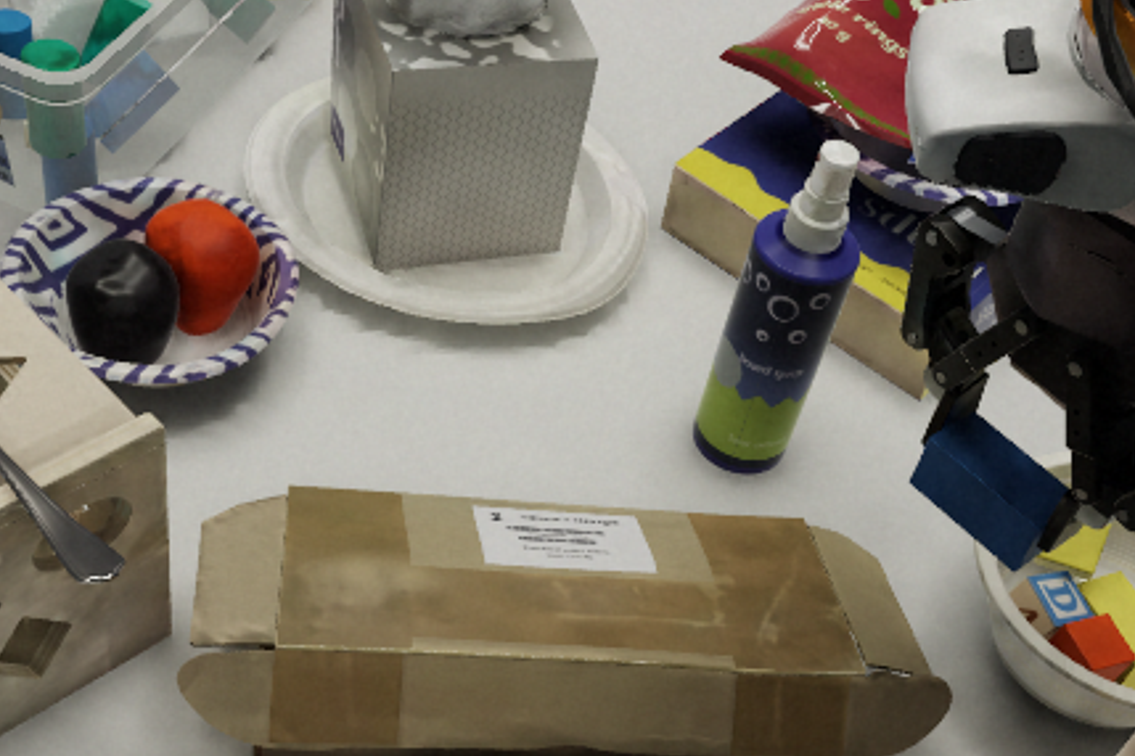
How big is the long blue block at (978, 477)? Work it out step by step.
True span ≈ 5.9 cm
Opposite edges: (928, 436), (1042, 531)
Span in the image = √((1042 − 928)² + (531 − 436)²) = 148 px
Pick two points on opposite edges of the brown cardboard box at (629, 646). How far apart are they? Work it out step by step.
True span ≈ 31.3 cm
Opposite edges: (190, 618), (928, 666)
Span in the image = √((928 − 190)² + (666 − 618)²) = 740 px
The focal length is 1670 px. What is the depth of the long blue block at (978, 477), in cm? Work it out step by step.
Depth = focal length × true span ÷ span in the image = 1670 × 5.9 ÷ 148 = 66.6 cm
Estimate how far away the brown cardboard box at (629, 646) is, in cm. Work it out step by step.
Depth = focal length × true span ÷ span in the image = 1670 × 31.3 ÷ 740 = 70.6 cm
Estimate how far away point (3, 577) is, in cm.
64.5
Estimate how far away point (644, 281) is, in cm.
95.3
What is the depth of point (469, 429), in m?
0.86
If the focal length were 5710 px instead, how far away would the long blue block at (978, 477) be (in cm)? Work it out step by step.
Depth = focal length × true span ÷ span in the image = 5710 × 5.9 ÷ 148 = 227.6 cm
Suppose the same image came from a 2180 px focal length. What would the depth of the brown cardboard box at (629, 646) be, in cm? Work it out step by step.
Depth = focal length × true span ÷ span in the image = 2180 × 31.3 ÷ 740 = 92.2 cm
